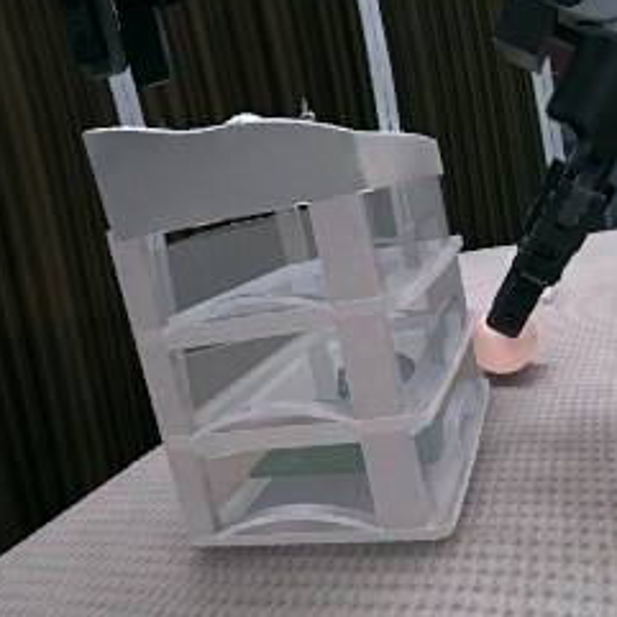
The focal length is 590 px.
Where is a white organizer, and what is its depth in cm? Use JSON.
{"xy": [293, 426], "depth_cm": 31.1}
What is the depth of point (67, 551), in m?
0.38
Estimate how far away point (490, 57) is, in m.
1.51
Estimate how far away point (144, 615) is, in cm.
29.8
